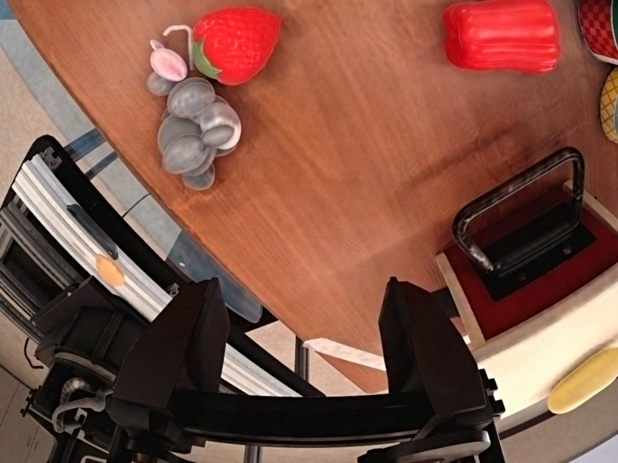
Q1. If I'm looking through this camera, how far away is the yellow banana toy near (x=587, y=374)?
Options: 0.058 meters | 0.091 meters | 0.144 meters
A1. 0.144 meters

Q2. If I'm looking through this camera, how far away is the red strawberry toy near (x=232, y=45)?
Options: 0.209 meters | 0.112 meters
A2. 0.112 meters

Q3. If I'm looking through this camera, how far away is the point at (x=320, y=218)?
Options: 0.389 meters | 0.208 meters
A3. 0.208 meters

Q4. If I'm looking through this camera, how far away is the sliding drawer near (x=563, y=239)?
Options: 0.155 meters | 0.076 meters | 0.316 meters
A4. 0.155 meters

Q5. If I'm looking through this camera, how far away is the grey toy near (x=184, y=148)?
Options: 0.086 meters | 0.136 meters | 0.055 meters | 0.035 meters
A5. 0.136 meters

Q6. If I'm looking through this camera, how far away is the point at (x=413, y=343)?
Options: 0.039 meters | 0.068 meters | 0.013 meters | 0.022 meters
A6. 0.068 meters

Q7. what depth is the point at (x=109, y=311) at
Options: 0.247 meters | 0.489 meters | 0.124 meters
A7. 0.247 meters

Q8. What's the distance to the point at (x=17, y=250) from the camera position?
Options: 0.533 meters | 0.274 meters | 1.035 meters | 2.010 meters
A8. 0.274 meters

